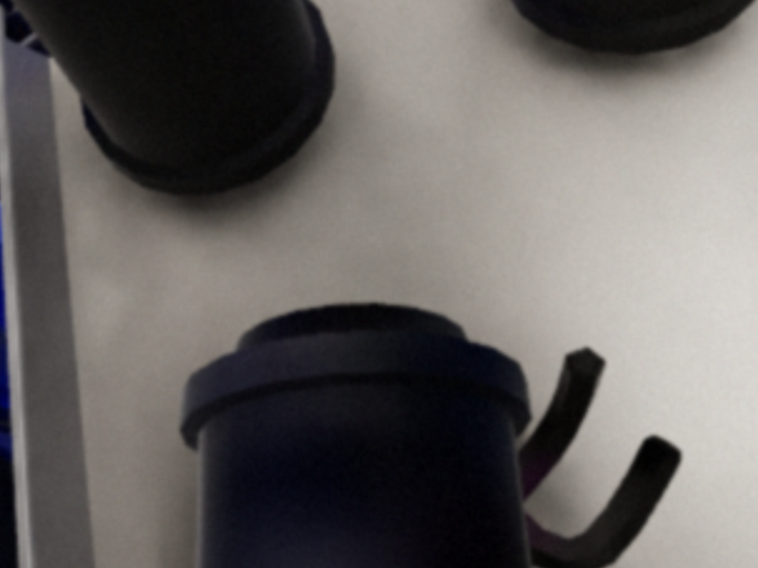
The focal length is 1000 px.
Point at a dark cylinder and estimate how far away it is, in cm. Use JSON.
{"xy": [341, 556], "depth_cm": 10.5}
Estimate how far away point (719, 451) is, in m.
0.14
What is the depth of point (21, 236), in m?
0.17
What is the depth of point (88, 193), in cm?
18.4
